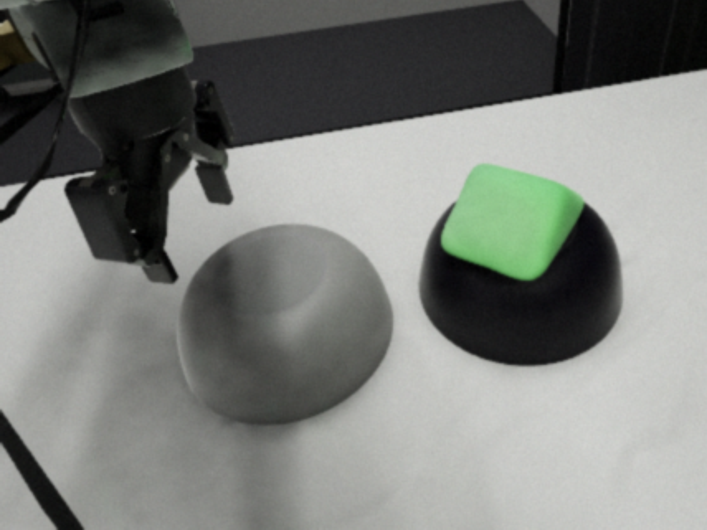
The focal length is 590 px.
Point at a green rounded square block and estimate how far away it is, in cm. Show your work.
Position in the image: (519, 245)
Edge pixels: (457, 201), (564, 240)
Span in the image = √((564 - 457)² + (240 - 201)²) = 114 px
Real span ≈ 8.1 cm
Distance from the camera = focal length × real span / span in the image = 590 × 8.1 / 114 = 41.9 cm
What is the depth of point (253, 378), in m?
0.390
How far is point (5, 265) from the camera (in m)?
0.555
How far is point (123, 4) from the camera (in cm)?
30.2
